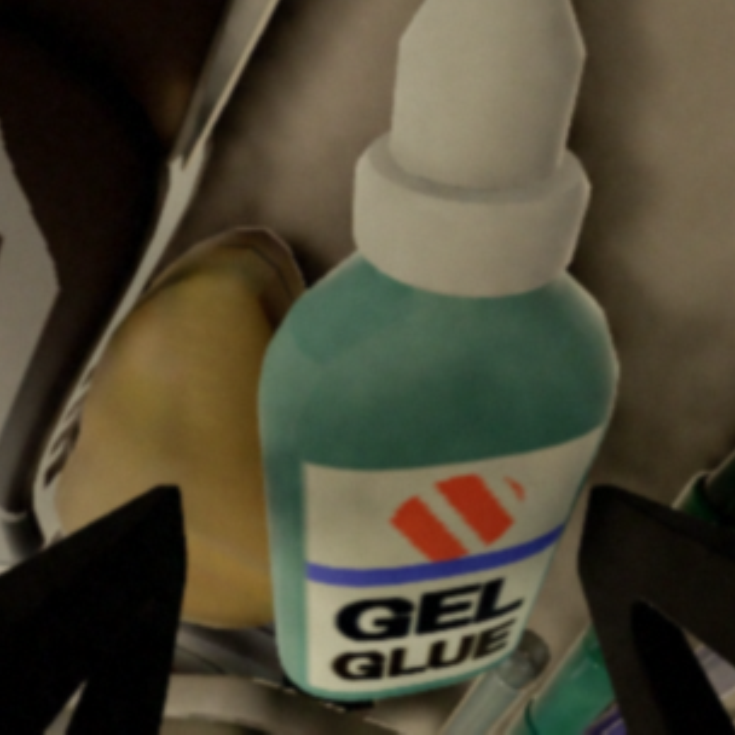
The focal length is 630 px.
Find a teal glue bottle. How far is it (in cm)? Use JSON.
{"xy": [441, 448], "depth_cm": 6.3}
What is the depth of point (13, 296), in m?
0.078
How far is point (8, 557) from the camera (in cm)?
12.5
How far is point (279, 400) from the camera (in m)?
0.064
